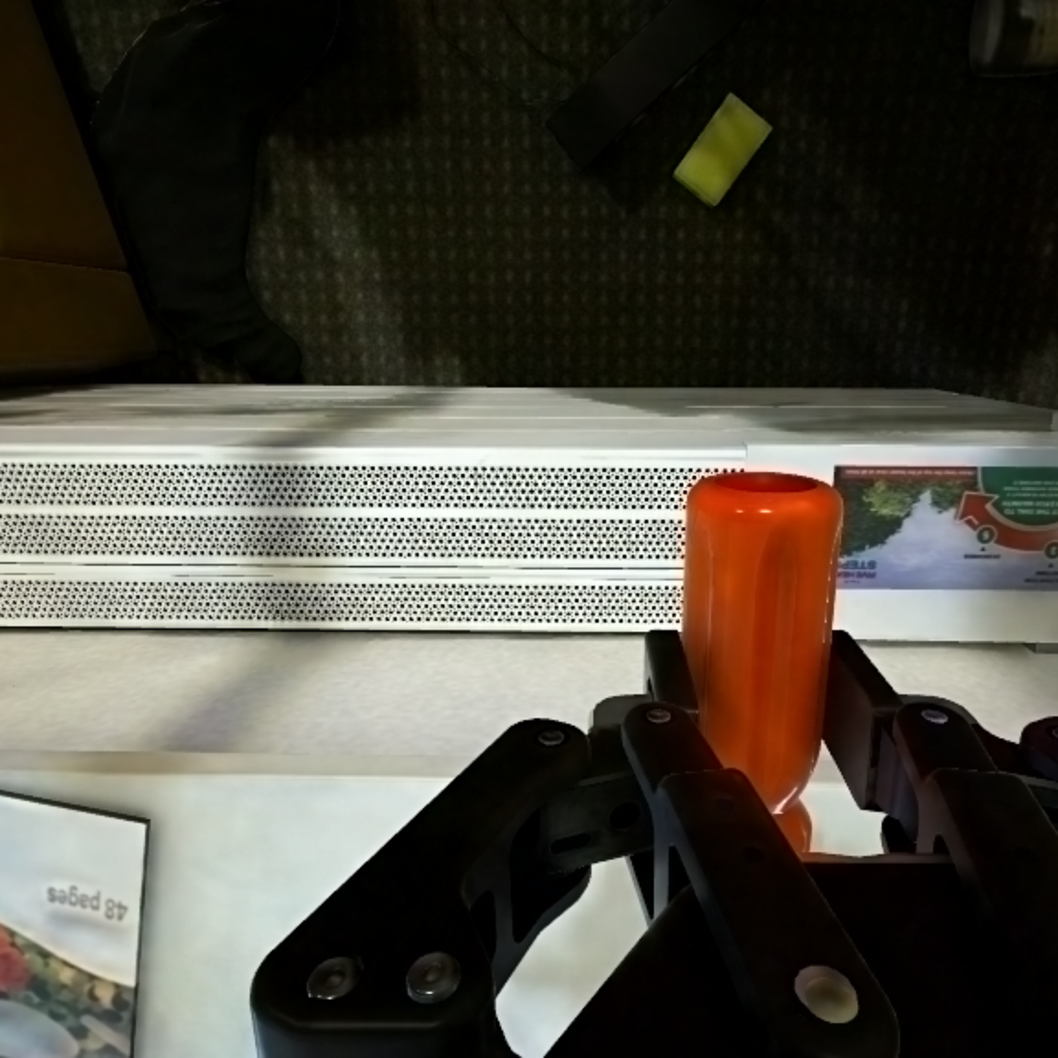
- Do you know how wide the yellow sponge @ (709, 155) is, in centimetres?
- Roughly 6.7 cm.
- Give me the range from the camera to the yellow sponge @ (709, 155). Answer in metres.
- I'd estimate 0.926 m.
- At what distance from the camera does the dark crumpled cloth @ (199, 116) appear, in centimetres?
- Maybe 88.0 cm.
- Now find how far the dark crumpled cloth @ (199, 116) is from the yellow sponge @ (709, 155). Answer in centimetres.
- Roughly 61.7 cm.
